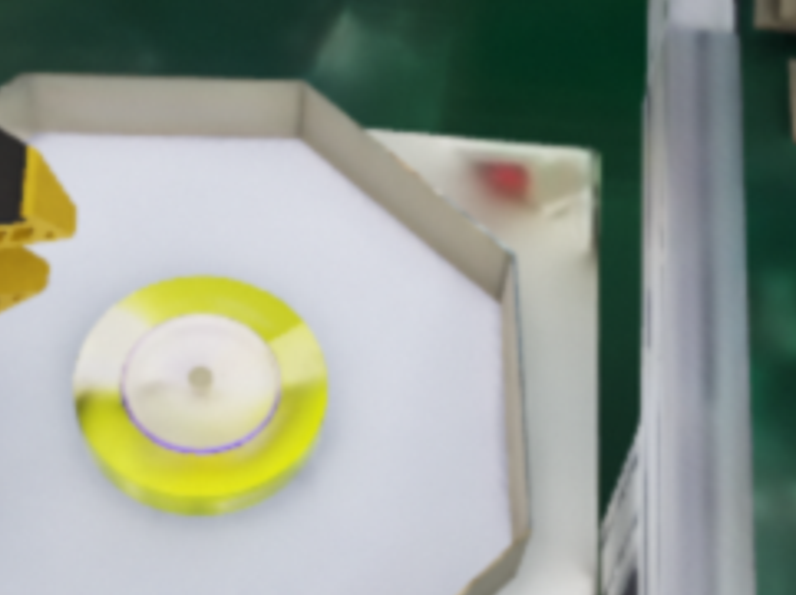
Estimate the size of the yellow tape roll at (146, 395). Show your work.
Actual span ≈ 12.2 cm
Edge pixels: (73, 395), (326, 395)
Apparent span = 326 - 73 = 253 px
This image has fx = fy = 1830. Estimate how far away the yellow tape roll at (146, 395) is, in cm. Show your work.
Depth = focal length · actual span / apparent span = 1830 · 12.2 / 253 = 88.2 cm
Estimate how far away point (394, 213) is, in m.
0.976
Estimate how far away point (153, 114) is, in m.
0.996
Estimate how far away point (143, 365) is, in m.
0.905
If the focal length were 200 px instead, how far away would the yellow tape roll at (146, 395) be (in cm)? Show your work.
Depth = focal length · actual span / apparent span = 200 · 12.2 / 253 = 9.6 cm
